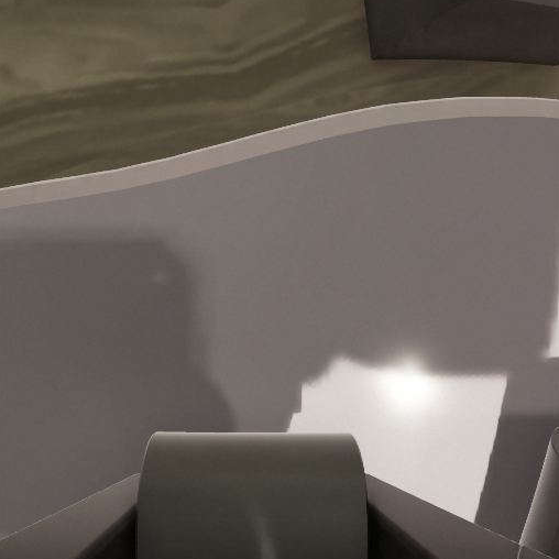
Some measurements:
Straight-line distance, the spot at pixel (x=373, y=482) to the small grey pipe ring at (x=261, y=504): 2.0 centimetres.
The spot at pixel (x=146, y=480) is at a depth of 6.4 centimetres.
Between the spot at pixel (x=463, y=47) and the spot at pixel (x=435, y=15), the distance is 8.6 centimetres.
The camera sees the small grey pipe ring at (x=261, y=504) at a depth of 6.2 centimetres.
Relative to the camera, the spot at pixel (x=373, y=482) sits at a depth of 7.5 centimetres.
Between the spot at pixel (x=463, y=47) and the spot at pixel (x=499, y=14), the nearer to the camera turns out to be the spot at pixel (x=499, y=14).
